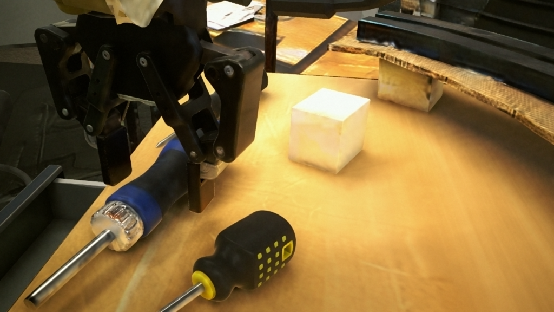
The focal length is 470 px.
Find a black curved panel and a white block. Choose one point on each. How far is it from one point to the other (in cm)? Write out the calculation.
Black curved panel: pixel (485, 70), depth ≈ 40.3 cm
White block: pixel (327, 127), depth ≈ 35.4 cm
Gap across the image ≈ 15.0 cm
Depth gap = 40.3 − 35.4 = 4.9 cm
Total distance = √(gap across the image² + depth gap²) = √(15.0² + 4.9²) = 15.8 cm
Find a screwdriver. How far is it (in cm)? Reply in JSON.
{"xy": [246, 240], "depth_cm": 24.6}
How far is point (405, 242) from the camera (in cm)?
29.6
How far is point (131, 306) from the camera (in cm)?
24.4
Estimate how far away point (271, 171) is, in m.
0.37
